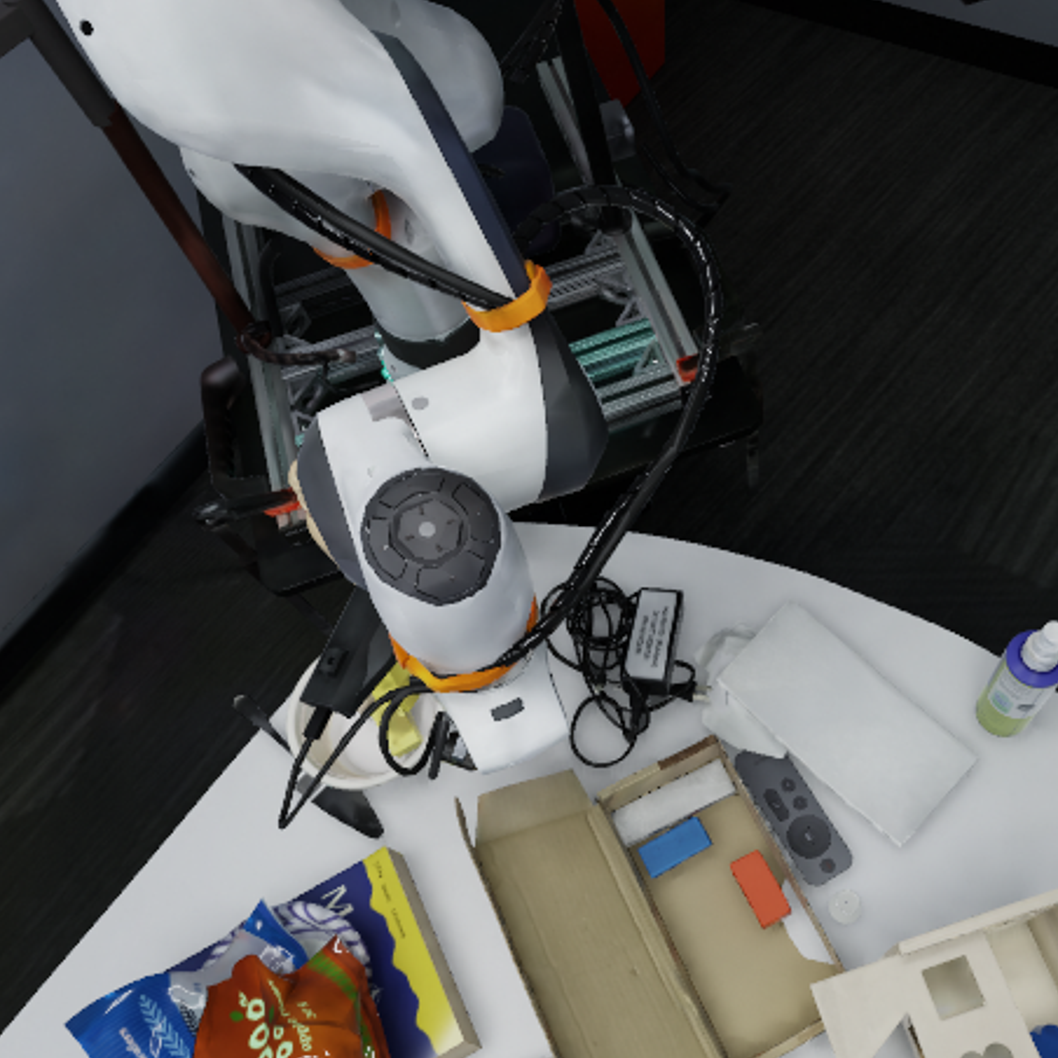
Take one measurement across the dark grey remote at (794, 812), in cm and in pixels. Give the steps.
Physical span ≈ 13.1 cm
Opposite edges: (758, 754), (835, 877)
Span in the image = √((835 - 758)² + (877 - 754)²) = 145 px
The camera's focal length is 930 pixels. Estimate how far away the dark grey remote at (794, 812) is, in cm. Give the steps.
Depth = focal length × physical span / span in the image = 930 × 13.1 / 145 = 84.0 cm
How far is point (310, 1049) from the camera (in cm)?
69.0
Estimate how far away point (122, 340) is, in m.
1.792
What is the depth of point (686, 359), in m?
1.030
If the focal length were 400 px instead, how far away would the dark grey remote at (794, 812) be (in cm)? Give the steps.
Depth = focal length × physical span / span in the image = 400 × 13.1 / 145 = 36.1 cm
